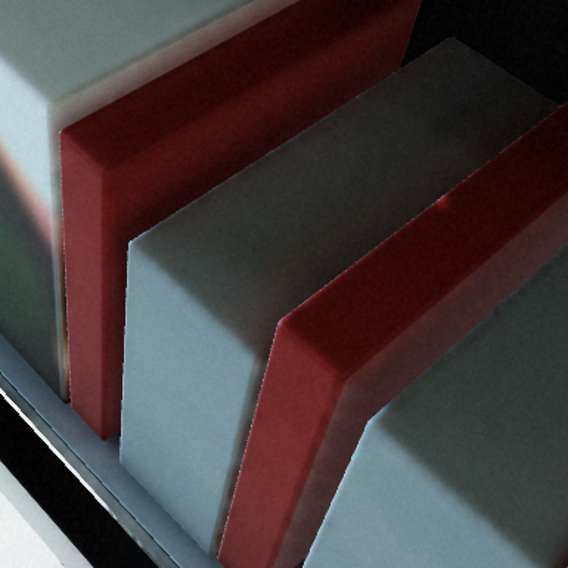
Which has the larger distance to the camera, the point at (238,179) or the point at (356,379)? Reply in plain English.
The point at (238,179) is further away.
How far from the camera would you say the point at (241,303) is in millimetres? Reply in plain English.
Looks like 277 mm.
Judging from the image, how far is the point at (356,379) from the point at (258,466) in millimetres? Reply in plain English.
~66 mm
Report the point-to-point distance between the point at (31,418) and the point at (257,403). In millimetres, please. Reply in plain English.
approx 169 mm
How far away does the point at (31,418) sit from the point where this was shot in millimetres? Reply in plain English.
That's 416 mm.
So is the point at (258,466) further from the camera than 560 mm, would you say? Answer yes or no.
No.
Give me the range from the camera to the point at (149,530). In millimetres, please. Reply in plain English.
Depth: 382 mm.
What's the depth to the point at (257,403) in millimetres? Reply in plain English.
The camera is 283 mm from the point at (257,403).
